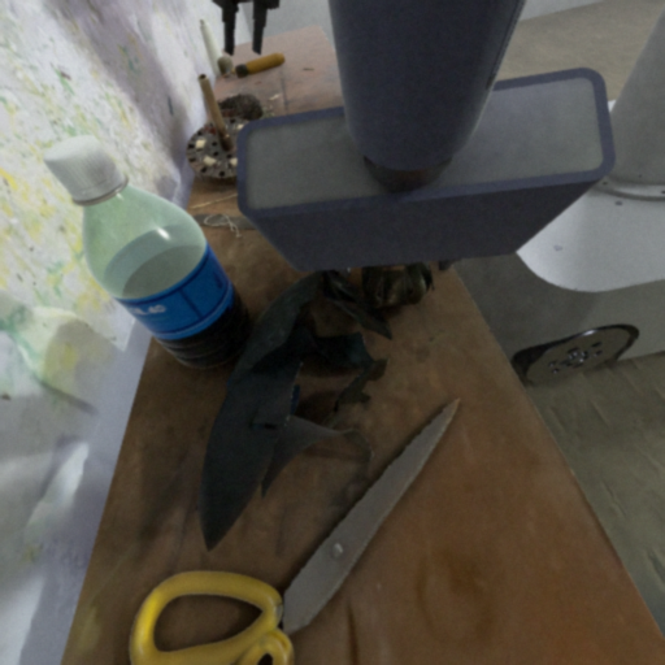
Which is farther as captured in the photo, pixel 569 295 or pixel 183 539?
pixel 569 295

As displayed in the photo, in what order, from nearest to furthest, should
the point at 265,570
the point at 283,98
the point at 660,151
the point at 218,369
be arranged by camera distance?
1. the point at 265,570
2. the point at 218,369
3. the point at 660,151
4. the point at 283,98

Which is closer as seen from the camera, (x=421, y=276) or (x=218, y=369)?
(x=421, y=276)

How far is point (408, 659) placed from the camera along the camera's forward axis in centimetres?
16.6

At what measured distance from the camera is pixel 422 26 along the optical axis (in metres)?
0.063

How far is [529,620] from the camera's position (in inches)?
6.59

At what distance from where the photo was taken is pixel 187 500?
23.0cm

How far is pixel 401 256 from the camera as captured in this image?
196mm

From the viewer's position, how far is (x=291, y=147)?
140 millimetres

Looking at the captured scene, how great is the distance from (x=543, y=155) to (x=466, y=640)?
0.234 m

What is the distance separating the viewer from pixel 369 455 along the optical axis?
0.222 metres

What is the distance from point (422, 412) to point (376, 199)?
6.56 inches

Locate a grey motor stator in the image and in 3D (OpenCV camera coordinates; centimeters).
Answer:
(209, 165), at (-18.8, -25.5, 48.8)

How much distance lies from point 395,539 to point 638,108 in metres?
0.756

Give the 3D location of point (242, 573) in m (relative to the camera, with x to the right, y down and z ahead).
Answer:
(-0.056, 0.151, 0.199)

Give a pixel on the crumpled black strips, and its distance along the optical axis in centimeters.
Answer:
(244, 427), 19.2 centimeters

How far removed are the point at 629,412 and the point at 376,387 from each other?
27.86 inches

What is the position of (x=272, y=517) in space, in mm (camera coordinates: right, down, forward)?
(-41, 125, 215)

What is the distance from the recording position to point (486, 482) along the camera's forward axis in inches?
8.16

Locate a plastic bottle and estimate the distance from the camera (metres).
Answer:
(190, 311), 0.234 metres
